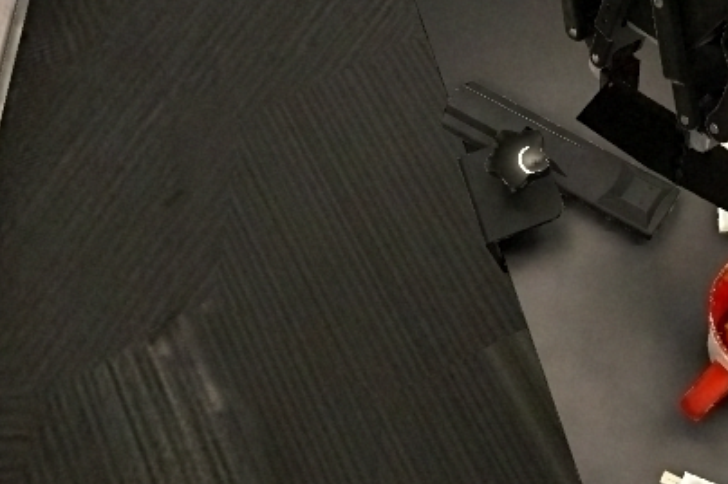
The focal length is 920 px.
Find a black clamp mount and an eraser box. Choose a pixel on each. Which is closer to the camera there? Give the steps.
Black clamp mount: pixel (501, 199), depth ≈ 70.5 cm
Eraser box: pixel (620, 100), depth ≈ 45.6 cm
Comparison: 45.6 < 70.5
Answer: eraser box
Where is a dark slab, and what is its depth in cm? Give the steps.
Position in the image: (633, 201)
Edge pixels: (448, 101), (668, 216)
Size in pixels = √((668 − 448)² + (216 − 101)²) = 248 px
Real size ≈ 20.3 cm
Distance from the camera = focal length × real size ÷ size in pixels = 920 × 20.3 ÷ 248 = 75.3 cm
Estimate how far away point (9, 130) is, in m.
1.85
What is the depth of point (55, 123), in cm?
184.3
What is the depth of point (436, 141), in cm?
172.0
